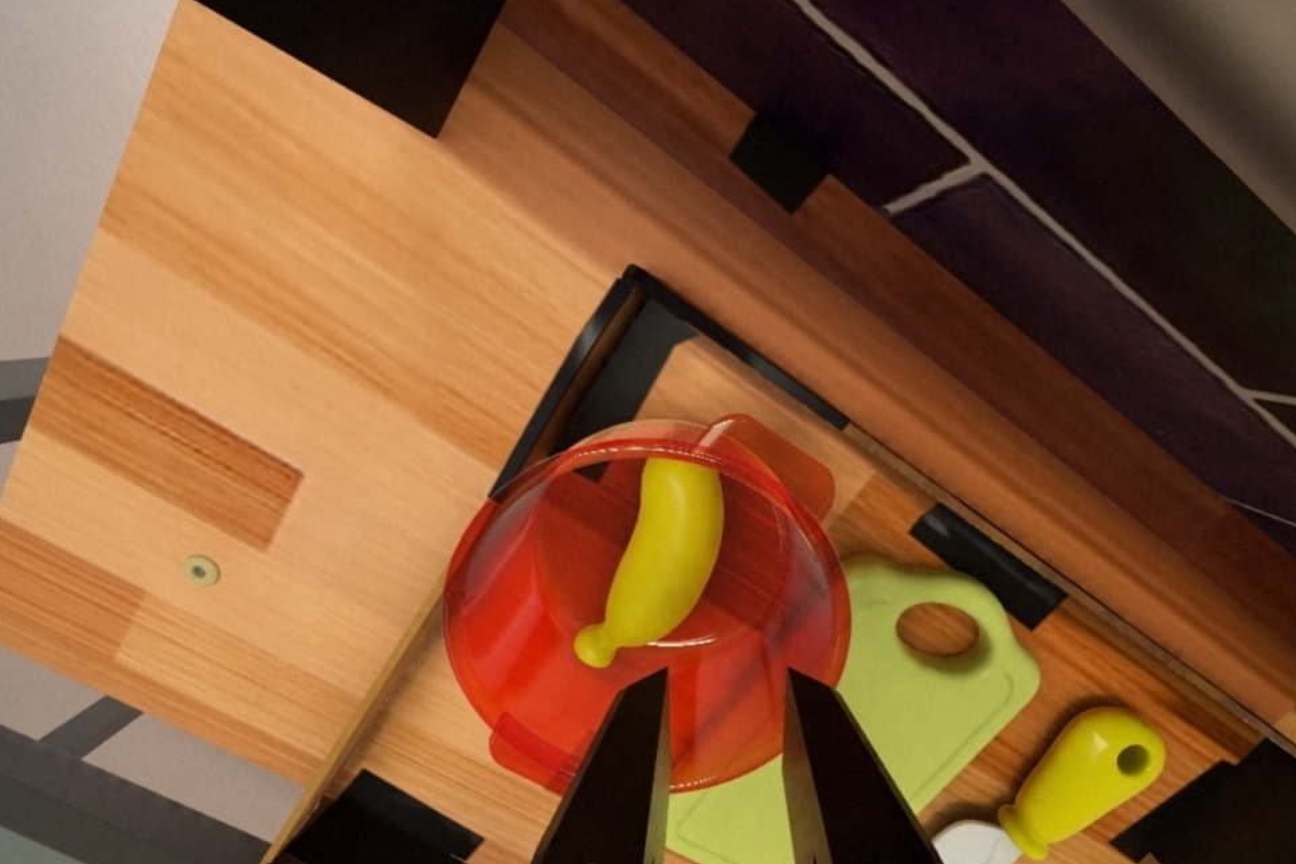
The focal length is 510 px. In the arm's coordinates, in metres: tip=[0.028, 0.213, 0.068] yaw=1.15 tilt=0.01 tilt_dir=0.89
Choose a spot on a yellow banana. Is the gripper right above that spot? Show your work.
Yellow banana: at (686, 500)
Spot straight below the gripper: (718, 567)
Gap right in the picture ~ -0.009 m
Gap up in the picture ~ 0.031 m
Picture right, in the arm's axes = (cos(yaw), sin(yaw)) = (cos(1.15), sin(1.15)) = (0.408, 0.913)
Picture up, in the arm's axes = (-sin(yaw), cos(yaw)) = (-0.913, 0.408)
Move = gap right * picture right + gap up * picture up = -0.009 * (0.408, 0.913) + 0.031 * (-0.913, 0.408) = (-0.032, 0.004) m
Goal = tip + move = (0.028, 0.213) + (-0.032, 0.004) = (-0.004, 0.217) m
Distance to move = sqrt((-0.032)**2 + 0.004**2) = 0.032 m
Lined up (within 0.02 m)? 0.032 >= 0.02, so no
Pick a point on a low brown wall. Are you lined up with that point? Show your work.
Low brown wall: at (1120, 625)
Spot straight below the gripper: (718, 567)
Gap right in the picture ~ 0.110 m
Gap up in the picture ~ -0.009 m
Picture right, in the arm's axes = (cos(yaw), sin(yaw)) = (cos(1.15), sin(1.15)) = (0.408, 0.913)
Picture up, in the arm's axes = (-sin(yaw), cos(yaw)) = (-0.913, 0.408)
Move = gap right * picture right + gap up * picture up = 0.110 * (0.408, 0.913) + (-0.009) * (-0.913, 0.408) = (0.053, 0.097) m
Goal = tip + move = (0.028, 0.213) + (0.053, 0.097) = (0.081, 0.310) m
Distance to move = sqrt(0.053**2 + 0.097**2) = 0.111 m
Lined up (within 0.02 m)? 0.111 >= 0.02, so no
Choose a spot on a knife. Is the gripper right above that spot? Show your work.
Knife: at (1081, 763)
Spot straight below the gripper: (718, 567)
Gap right in the picture ~ 0.116 m
Gap up in the picture ~ -0.065 m
Picture right, in the arm's axes = (cos(yaw), sin(yaw)) = (cos(1.15), sin(1.15)) = (0.408, 0.913)
Picture up, in the arm's axes = (-sin(yaw), cos(yaw)) = (-0.913, 0.408)
Move = gap right * picture right + gap up * picture up = 0.116 * (0.408, 0.913) + (-0.065) * (-0.913, 0.408) = (0.107, 0.079) m
Goal = tip + move = (0.028, 0.213) + (0.107, 0.079) = (0.135, 0.292) m
Distance to move = sqrt(0.107**2 + 0.079**2) = 0.133 m
Lined up (within 0.02 m)? 0.133 >= 0.02, so no
